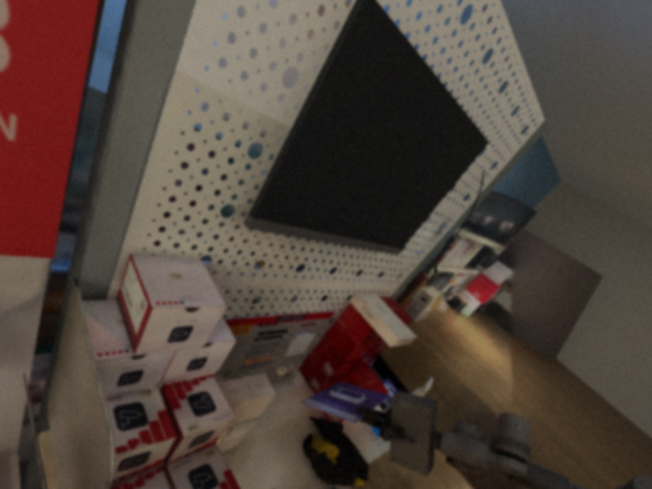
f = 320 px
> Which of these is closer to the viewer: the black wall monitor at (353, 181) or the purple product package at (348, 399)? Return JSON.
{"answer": "black wall monitor"}
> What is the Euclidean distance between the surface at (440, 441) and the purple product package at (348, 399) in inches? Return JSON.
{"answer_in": 9.9}
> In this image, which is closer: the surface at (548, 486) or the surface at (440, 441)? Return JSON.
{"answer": "surface at (440, 441)"}
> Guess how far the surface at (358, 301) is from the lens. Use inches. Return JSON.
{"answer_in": 37.6}
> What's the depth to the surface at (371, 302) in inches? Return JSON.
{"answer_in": 38.2}
